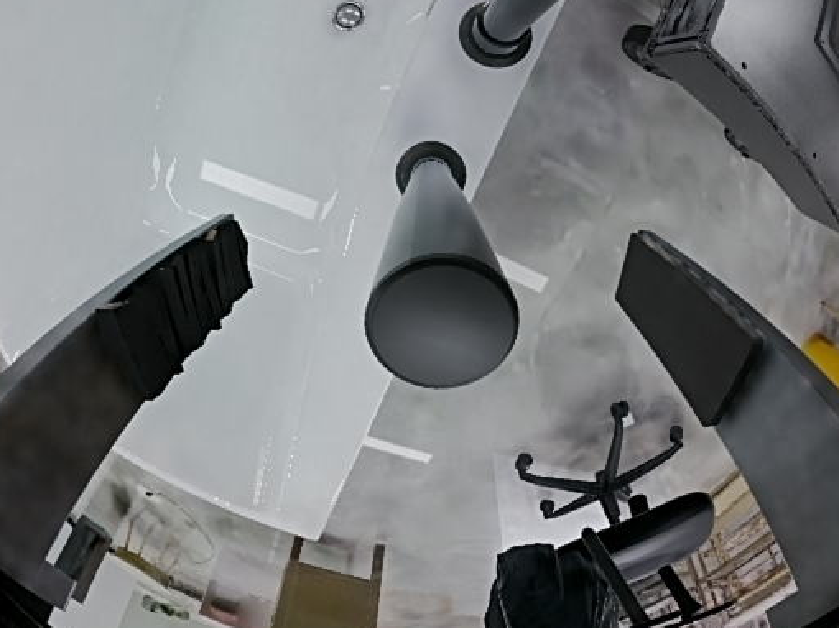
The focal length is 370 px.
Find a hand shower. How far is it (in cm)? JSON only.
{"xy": [464, 319], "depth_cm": 6.5}
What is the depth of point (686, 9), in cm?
34.2
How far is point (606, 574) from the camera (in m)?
0.662
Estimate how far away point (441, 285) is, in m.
0.061
